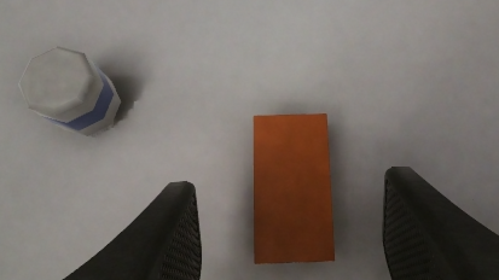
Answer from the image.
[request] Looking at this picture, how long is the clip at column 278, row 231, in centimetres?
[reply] approx. 4.6 cm
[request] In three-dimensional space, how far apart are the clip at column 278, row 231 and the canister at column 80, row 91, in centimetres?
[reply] approx. 7.5 cm
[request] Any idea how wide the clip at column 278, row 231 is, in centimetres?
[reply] approx. 2.4 cm
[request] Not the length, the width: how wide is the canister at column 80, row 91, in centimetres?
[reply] approx. 3.3 cm
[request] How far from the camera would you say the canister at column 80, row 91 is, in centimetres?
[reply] approx. 15.6 cm
